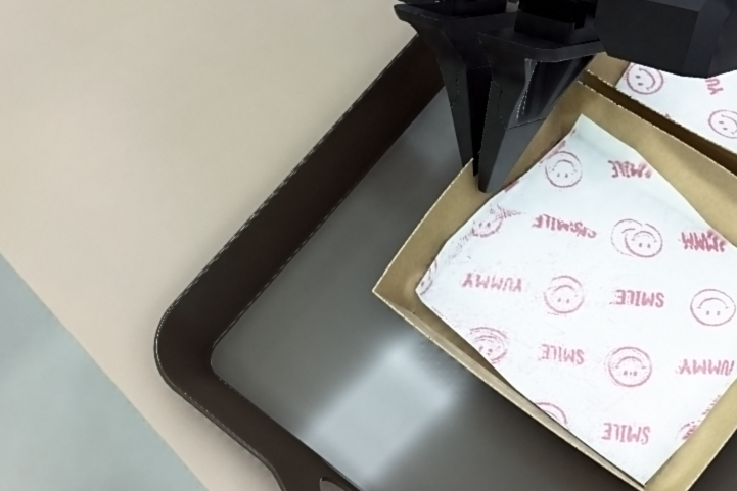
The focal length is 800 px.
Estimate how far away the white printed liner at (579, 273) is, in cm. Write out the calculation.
Physical span ≈ 12.9 cm
Edges: (491, 199), (723, 393)
Span in the image = √((723 − 491)² + (393 − 199)²) = 302 px
Distance from the camera = focal length × physical span ÷ span in the image = 800 × 12.9 ÷ 302 = 34.2 cm
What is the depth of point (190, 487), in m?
1.291
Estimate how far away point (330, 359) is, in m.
0.368
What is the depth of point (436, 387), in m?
0.358
